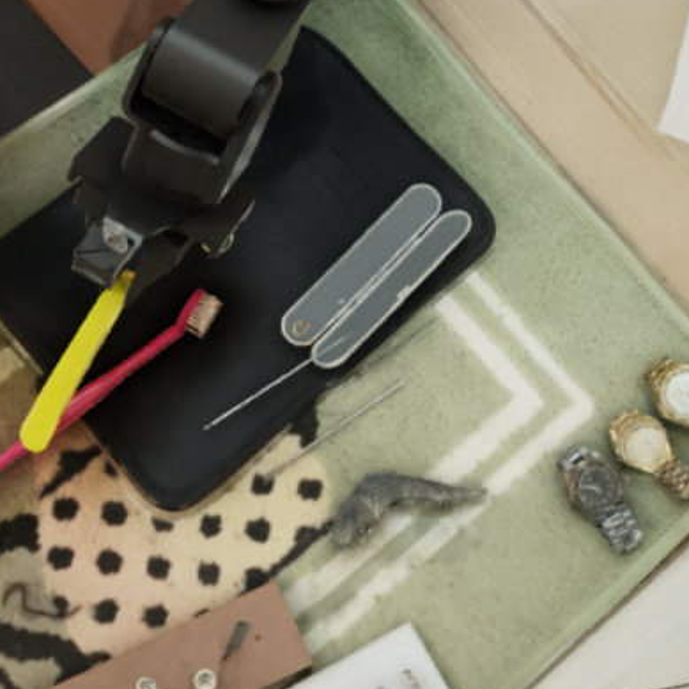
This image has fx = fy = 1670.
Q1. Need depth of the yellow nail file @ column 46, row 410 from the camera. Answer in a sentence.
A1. The yellow nail file @ column 46, row 410 is at a depth of 104.2 centimeters.

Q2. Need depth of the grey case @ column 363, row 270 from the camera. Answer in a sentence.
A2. The grey case @ column 363, row 270 is at a depth of 114.7 centimeters.

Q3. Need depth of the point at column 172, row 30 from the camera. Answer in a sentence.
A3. The point at column 172, row 30 is at a depth of 93.0 centimeters.

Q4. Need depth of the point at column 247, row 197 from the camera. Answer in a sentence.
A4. The point at column 247, row 197 is at a depth of 102.6 centimeters.

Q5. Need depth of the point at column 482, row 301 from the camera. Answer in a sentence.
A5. The point at column 482, row 301 is at a depth of 116.5 centimeters.

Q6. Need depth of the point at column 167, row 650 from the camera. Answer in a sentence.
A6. The point at column 167, row 650 is at a depth of 106.3 centimeters.

